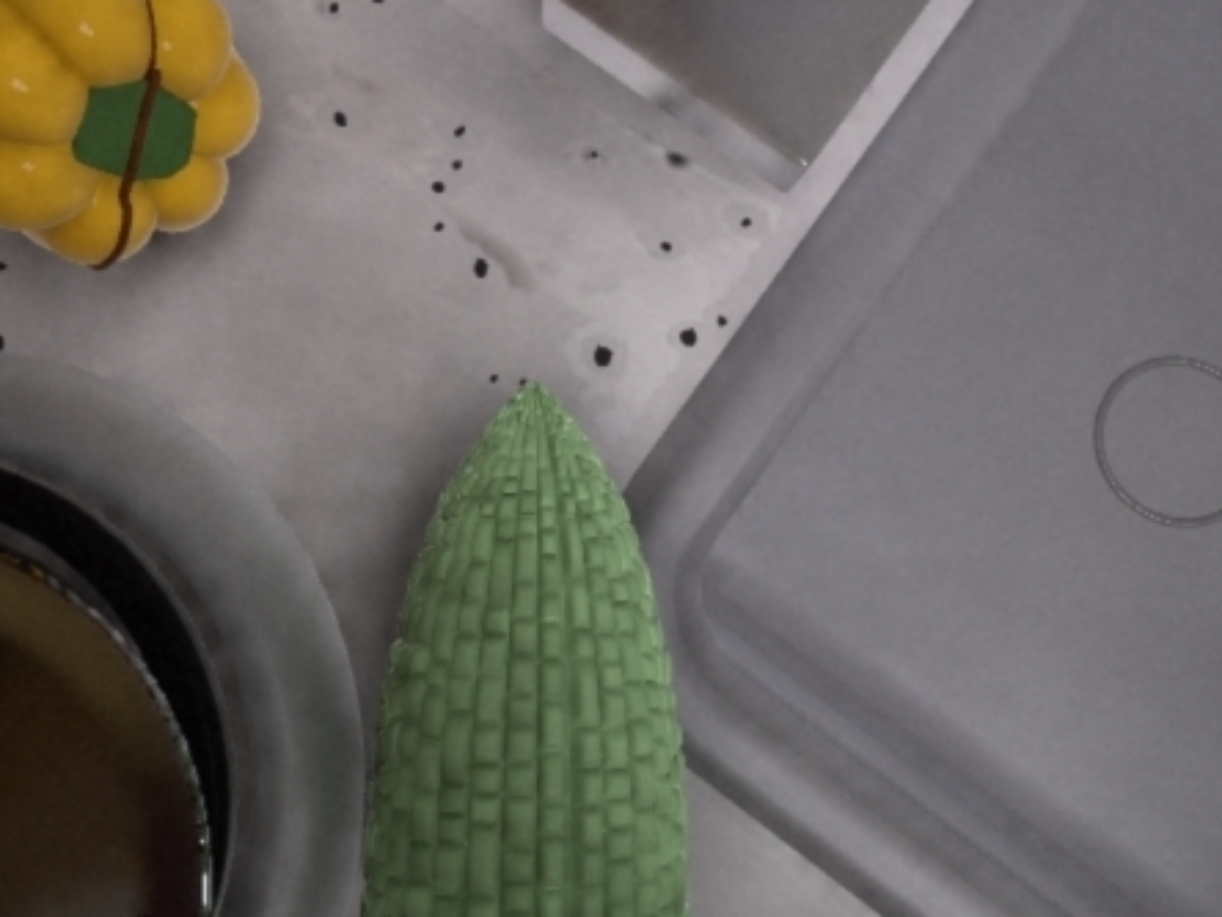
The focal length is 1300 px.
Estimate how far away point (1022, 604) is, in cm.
25.8
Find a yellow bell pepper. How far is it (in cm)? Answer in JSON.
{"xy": [86, 111], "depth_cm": 17.0}
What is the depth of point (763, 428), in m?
0.197
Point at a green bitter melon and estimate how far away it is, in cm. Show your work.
Location: (516, 554)
Opposite edges: (388, 656), (668, 656)
Apparent span = 668 - 388 = 280 px
Actual span ≈ 3.6 cm
Distance from the camera = focal length × actual span / apparent span = 1300 × 3.6 / 280 = 16.7 cm
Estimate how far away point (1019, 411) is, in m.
0.263
